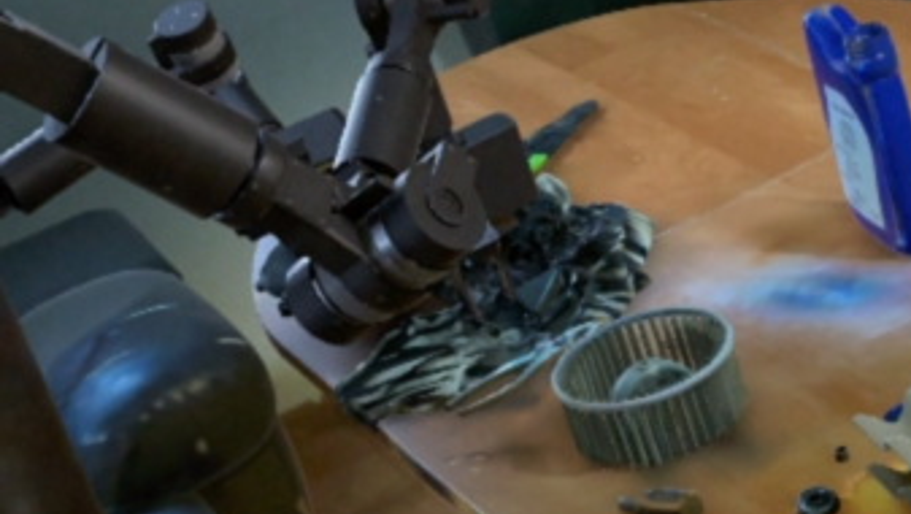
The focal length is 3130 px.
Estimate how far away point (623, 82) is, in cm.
321.4
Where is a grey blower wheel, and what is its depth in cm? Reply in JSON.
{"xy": [631, 396], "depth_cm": 252.2}
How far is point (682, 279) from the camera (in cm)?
277.9
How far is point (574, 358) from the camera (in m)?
2.568
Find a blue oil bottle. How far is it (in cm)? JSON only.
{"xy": [898, 158], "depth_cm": 264.3}
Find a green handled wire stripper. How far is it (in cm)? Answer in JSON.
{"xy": [536, 150], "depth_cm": 310.1}
